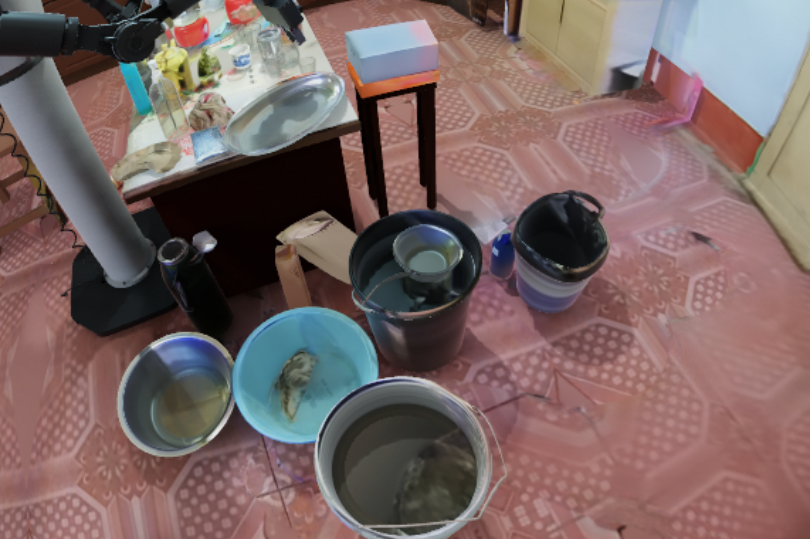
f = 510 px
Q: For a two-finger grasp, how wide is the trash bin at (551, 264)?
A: ~0.25m.
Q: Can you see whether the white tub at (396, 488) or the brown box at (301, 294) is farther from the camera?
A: The brown box.
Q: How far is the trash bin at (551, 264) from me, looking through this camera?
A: ~1.26m.
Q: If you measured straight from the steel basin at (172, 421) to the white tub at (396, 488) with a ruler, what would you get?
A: ~0.72m.
